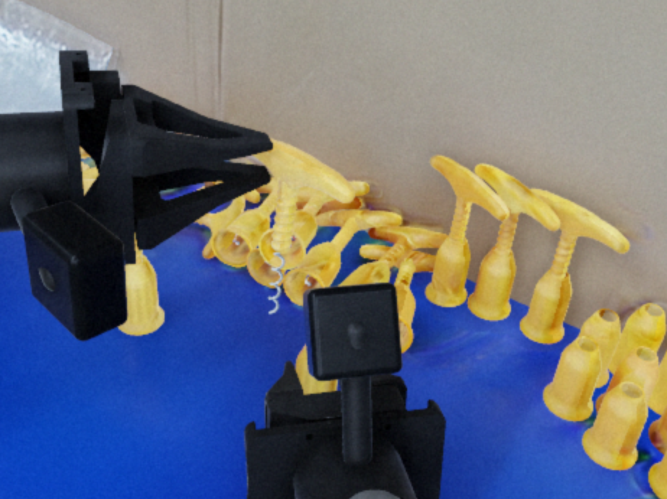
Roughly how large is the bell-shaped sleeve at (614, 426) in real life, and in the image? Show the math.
Physical span ≈ 5.7 cm
Edge pixels: (604, 467), (626, 382)
Span in the image = sqrt((626 - 604)^2 + (467 - 382)^2) = 88 px
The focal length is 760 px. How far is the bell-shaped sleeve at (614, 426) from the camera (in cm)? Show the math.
Distance = focal length * physical span / span in the image = 760 * 5.7 / 88 = 49.2 cm
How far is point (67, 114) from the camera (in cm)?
32.7
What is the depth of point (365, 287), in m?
0.35
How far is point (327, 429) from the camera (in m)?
0.37
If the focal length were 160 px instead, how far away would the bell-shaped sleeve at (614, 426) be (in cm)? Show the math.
Distance = focal length * physical span / span in the image = 160 * 5.7 / 88 = 10.4 cm
